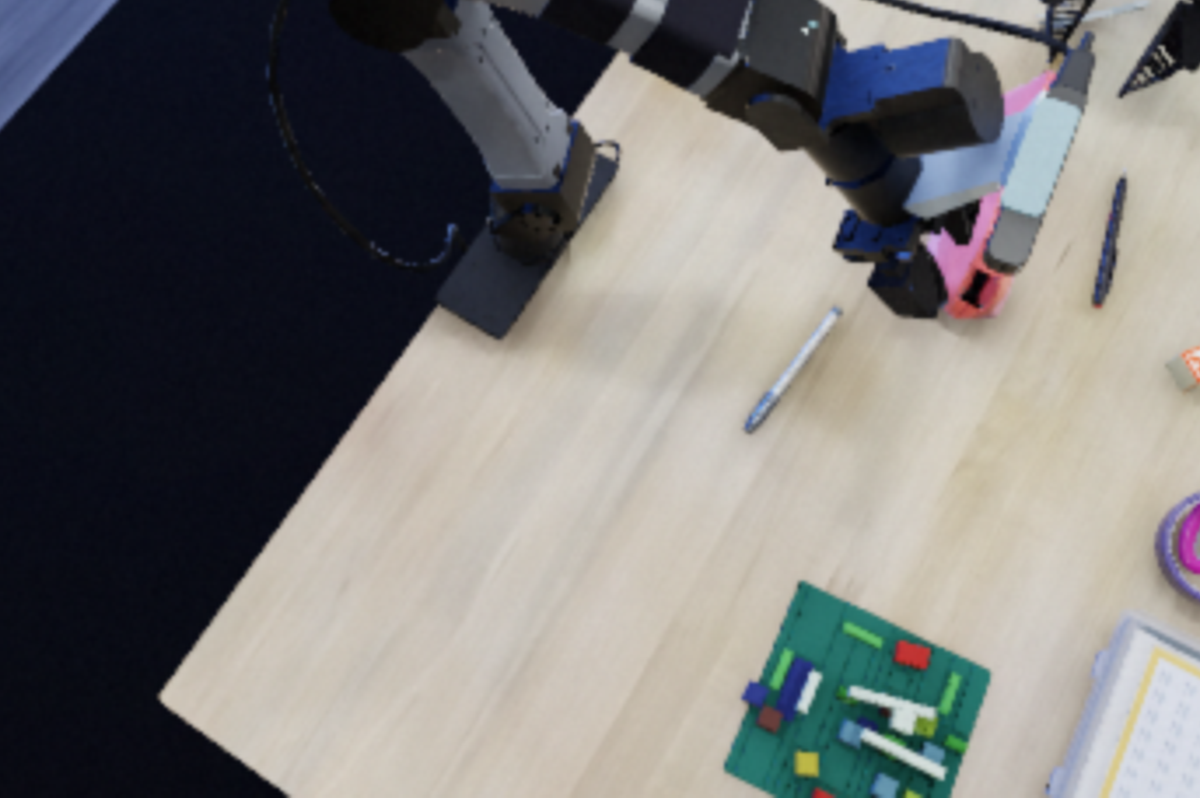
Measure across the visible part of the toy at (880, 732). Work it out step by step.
Actual size: about 15.7 cm
Opposite edges: (763, 675), (957, 769)
Size in the image = sqrt((957 - 763)^2 + (769 - 675)^2) = 216 px
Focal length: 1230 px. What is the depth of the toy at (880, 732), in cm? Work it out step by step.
Depth = focal length * actual size / size in the image = 1230 * 15.7 / 216 = 89.4 cm
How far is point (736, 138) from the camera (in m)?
1.145
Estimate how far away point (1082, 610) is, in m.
0.975
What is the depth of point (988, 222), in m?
1.009
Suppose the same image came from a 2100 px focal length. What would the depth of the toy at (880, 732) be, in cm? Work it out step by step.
Depth = focal length * actual size / size in the image = 2100 * 15.7 / 216 = 152.6 cm
